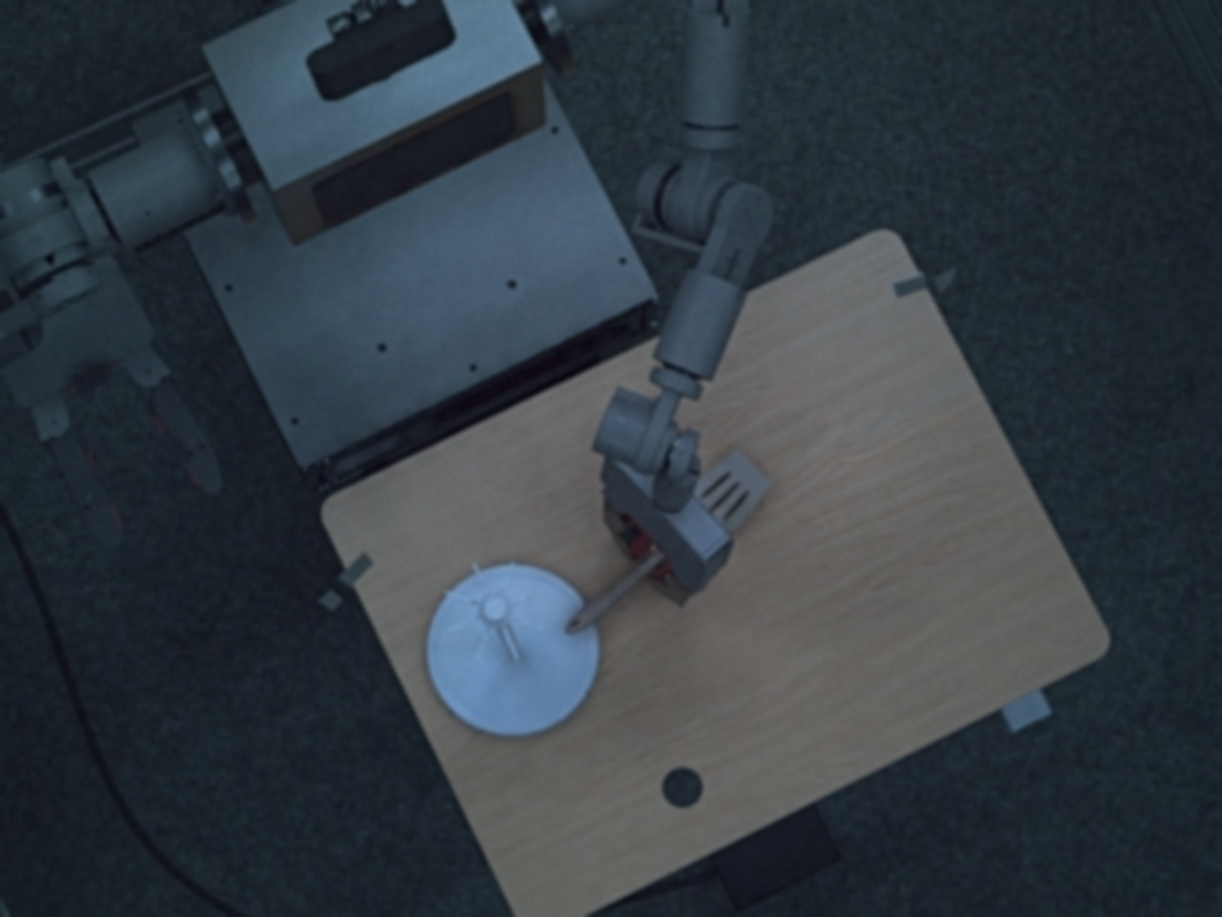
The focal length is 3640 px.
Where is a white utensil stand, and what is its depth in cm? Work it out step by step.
Position in the image: (545, 677)
Endpoints: (435, 614), (591, 687)
Apparent size = sqrt((591 - 435)^2 + (687 - 614)^2) = 172 px
True size ≈ 21.0 cm
Distance = focal length * true size / apparent size = 3640 * 21.0 / 172 = 444.4 cm
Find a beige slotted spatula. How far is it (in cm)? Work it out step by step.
Position in the image: (751, 474)
Endpoints: (710, 468), (752, 509)
Apparent size = sqrt((752 - 710)^2 + (509 - 468)^2) = 59 px
True size ≈ 7.4 cm
Distance = focal length * true size / apparent size = 3640 * 7.4 / 59 = 456.5 cm
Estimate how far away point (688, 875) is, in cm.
497.9
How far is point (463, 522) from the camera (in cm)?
445.7
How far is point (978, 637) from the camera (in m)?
4.43
